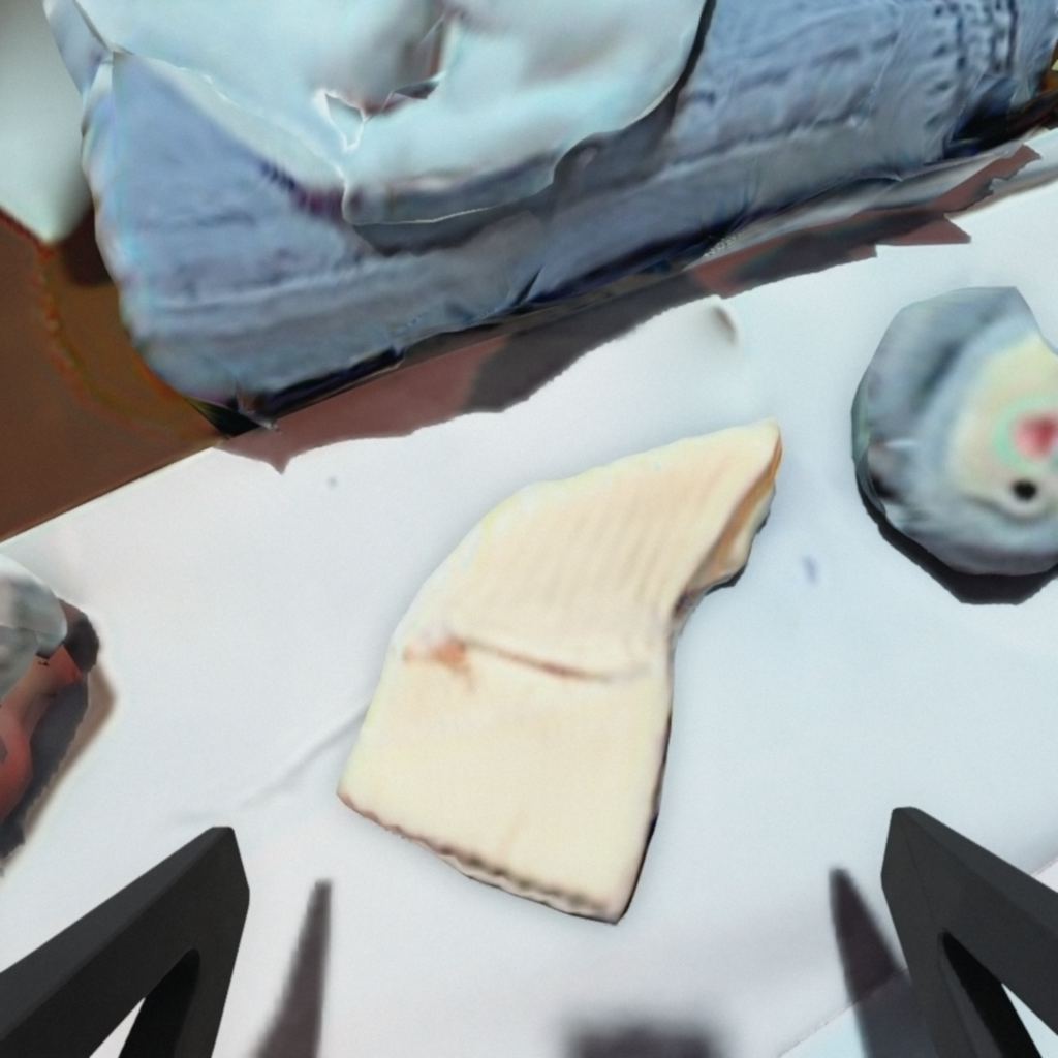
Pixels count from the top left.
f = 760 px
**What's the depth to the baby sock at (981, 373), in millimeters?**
145 millimeters

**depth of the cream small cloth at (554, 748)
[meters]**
0.142 meters

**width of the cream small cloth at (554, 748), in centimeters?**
5.3 centimeters

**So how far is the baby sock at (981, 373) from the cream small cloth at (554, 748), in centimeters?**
10.8 centimeters

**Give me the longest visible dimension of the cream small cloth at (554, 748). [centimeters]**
8.5 centimeters

